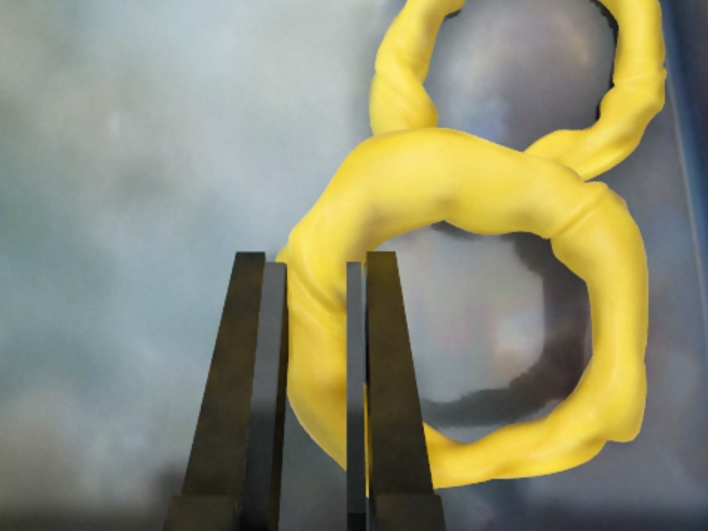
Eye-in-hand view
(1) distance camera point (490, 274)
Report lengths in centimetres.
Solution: 18.2 centimetres.
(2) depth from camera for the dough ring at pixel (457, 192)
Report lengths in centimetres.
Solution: 13.2 centimetres.
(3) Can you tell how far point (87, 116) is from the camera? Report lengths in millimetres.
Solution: 177 millimetres.
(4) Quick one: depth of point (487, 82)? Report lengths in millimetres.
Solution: 178 millimetres.
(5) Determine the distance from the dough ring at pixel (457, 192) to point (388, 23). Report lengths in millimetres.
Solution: 57 millimetres.
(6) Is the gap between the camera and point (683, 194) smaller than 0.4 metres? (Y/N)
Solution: Y.
